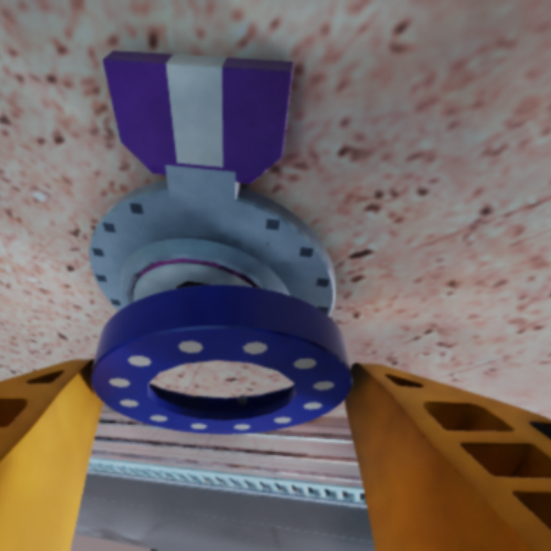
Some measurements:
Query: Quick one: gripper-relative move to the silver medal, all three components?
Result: 0.1 inches left / 2.5 inches up / 0.3 inches forward
